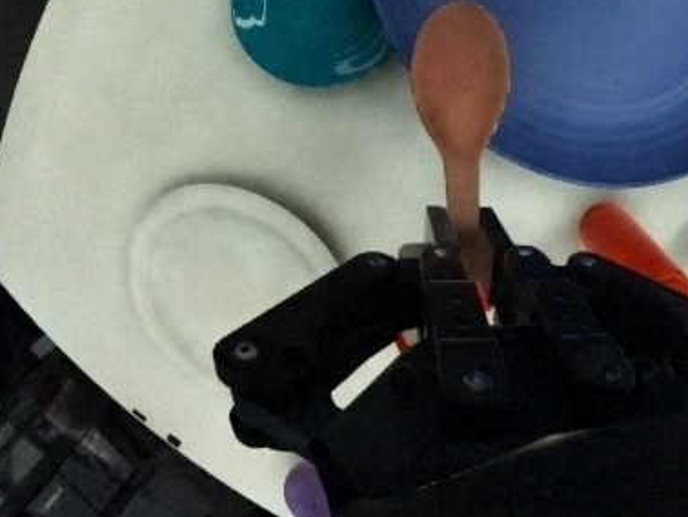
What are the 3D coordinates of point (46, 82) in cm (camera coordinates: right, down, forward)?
(-23.8, -12.7, 28.5)

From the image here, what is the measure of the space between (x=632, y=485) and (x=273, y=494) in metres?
0.460

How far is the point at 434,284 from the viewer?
0.342 feet

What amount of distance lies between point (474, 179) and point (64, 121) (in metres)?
0.309

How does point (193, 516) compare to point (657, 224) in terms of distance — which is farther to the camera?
point (193, 516)

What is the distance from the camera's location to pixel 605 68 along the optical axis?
19.6 cm

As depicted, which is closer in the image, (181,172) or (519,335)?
(519,335)

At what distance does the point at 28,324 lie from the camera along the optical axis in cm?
131.4

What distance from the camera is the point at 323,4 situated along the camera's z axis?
215 mm

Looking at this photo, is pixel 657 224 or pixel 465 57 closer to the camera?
pixel 465 57

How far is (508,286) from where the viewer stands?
12.9cm

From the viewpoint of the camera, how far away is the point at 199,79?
25.7cm

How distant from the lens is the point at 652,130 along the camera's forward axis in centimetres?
20.0

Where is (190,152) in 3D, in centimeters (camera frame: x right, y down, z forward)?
(-10.2, -6.7, 27.9)

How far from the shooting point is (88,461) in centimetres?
110.9

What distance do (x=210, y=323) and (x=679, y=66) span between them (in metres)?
0.357

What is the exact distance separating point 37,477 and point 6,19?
1.452m
